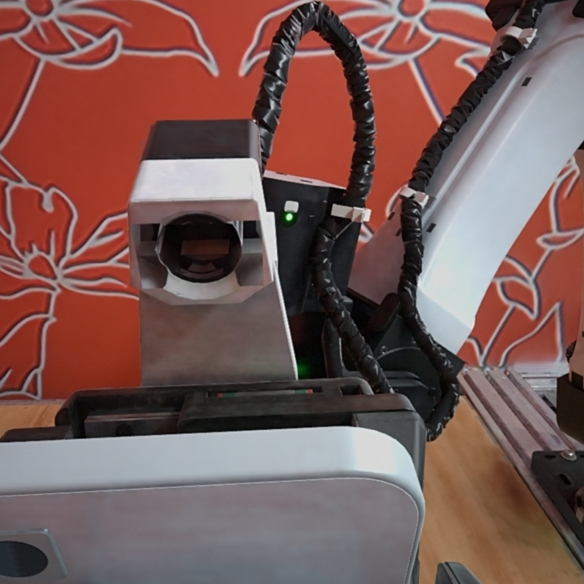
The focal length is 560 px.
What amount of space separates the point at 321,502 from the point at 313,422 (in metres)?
0.089

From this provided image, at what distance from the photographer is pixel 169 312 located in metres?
0.162

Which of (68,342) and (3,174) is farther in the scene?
(68,342)

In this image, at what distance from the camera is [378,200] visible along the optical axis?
2.300ft

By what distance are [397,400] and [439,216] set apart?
137 mm

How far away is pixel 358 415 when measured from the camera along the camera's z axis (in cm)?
16.2

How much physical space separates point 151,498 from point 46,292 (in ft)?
2.350

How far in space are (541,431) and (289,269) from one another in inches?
20.41

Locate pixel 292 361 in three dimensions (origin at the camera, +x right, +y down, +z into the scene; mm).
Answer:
(0, 22, 182)

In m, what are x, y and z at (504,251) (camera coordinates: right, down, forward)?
(0.112, -0.021, 0.297)

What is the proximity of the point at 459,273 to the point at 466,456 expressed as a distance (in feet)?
1.212

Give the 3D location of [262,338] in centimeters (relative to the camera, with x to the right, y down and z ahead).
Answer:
(-0.9, 1.4, 17.3)

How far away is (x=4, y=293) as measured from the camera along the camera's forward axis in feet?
2.362

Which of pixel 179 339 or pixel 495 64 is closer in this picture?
pixel 179 339

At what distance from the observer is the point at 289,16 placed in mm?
197

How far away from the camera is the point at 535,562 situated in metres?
0.456

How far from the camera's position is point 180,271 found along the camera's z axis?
0.456 ft

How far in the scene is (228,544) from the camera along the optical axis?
0.079 m

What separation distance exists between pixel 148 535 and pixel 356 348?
16.6 cm

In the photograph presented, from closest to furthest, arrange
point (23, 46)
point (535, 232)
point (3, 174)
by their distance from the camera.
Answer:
1. point (23, 46)
2. point (3, 174)
3. point (535, 232)

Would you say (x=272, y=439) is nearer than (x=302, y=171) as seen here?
Yes

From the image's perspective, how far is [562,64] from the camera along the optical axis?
27.2 centimetres

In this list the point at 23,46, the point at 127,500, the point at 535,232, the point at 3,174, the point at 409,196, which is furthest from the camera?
the point at 535,232
